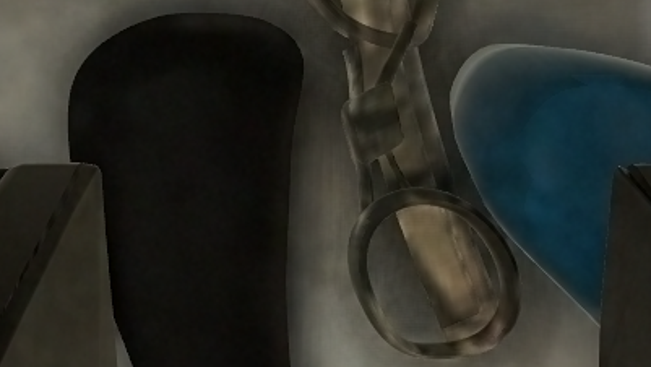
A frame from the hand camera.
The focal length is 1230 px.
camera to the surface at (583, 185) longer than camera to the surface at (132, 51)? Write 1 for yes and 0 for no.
0
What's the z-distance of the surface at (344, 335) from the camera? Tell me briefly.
The depth of the surface at (344, 335) is 19.6 cm.
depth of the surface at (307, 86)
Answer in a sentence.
The camera's distance to the surface at (307, 86) comes out to 18.8 cm.
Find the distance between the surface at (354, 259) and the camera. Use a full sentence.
From the viewpoint of this photo, the surface at (354, 259) is 18.2 cm away.
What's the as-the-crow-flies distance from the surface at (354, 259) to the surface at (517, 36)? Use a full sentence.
Taking depth into account, the surface at (354, 259) and the surface at (517, 36) are 4.2 cm apart.
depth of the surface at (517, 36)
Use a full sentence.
The estimated depth of the surface at (517, 36) from the camera is 18.5 cm.
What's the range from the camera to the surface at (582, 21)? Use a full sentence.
From where the picture was taken, the surface at (582, 21) is about 18.5 cm away.
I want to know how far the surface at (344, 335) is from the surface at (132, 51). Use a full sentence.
In the real scene, the surface at (344, 335) and the surface at (132, 51) are separated by 5.6 cm, point to point.
